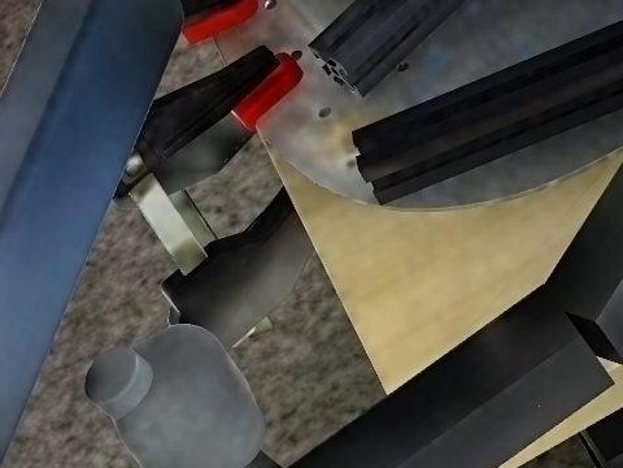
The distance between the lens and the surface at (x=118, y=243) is 2.88 m.
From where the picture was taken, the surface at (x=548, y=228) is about 1.73 m away.
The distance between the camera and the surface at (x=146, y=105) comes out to 1.12 m.
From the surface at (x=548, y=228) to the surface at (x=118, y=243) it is 1.18 m.
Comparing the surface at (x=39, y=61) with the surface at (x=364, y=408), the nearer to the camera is the surface at (x=39, y=61).
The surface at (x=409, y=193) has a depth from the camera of 1.77 m.
